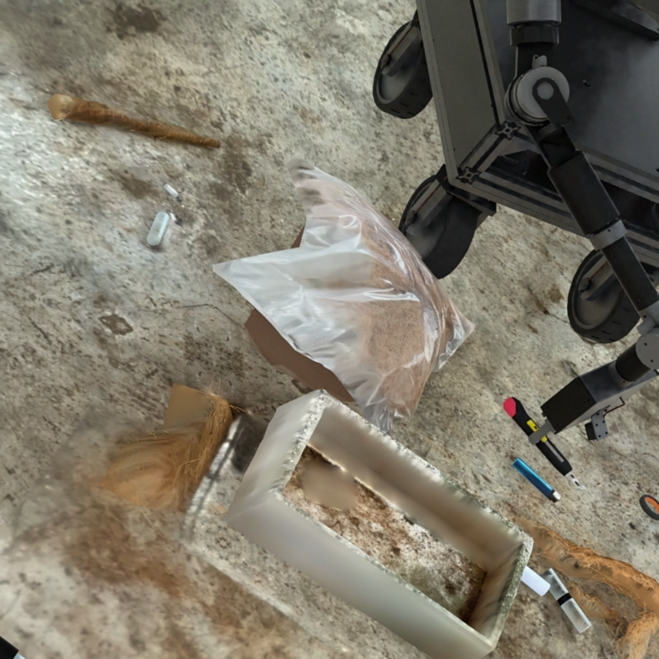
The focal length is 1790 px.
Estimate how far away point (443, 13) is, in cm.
254.1
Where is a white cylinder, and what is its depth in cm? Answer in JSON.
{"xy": [565, 603], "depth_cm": 233.5}
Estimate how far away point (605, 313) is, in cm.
267.2
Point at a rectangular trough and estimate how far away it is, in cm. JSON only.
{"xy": [445, 579], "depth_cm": 223.1}
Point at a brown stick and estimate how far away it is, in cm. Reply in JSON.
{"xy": [157, 127], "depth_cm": 249.2}
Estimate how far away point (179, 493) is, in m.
2.098
